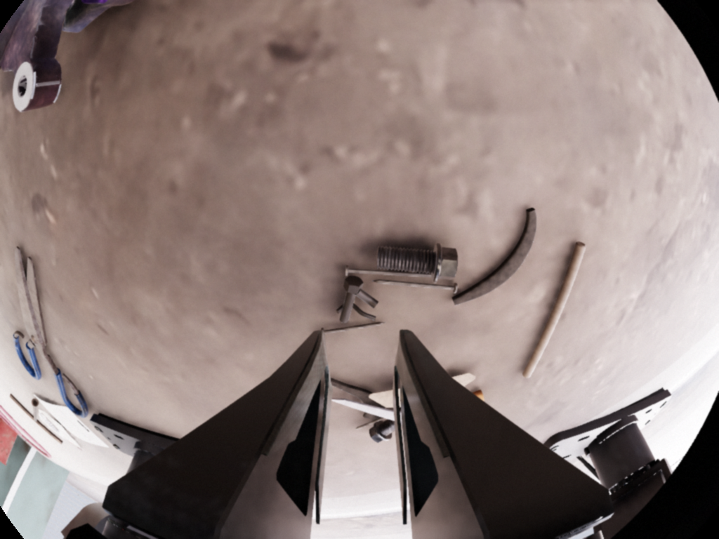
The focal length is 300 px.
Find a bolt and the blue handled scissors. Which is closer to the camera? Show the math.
Bolt: pixel (410, 261), depth: about 9.9 cm
Blue handled scissors: pixel (31, 325), depth: about 13.5 cm
Compare the depths: 9.9 < 13.5
Closer: bolt
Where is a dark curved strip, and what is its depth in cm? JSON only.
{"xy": [526, 243], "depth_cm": 10.2}
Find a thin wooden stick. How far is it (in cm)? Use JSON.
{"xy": [538, 354], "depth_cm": 13.1}
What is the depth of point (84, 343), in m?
0.15
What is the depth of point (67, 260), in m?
0.11
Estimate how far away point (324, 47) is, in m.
0.07
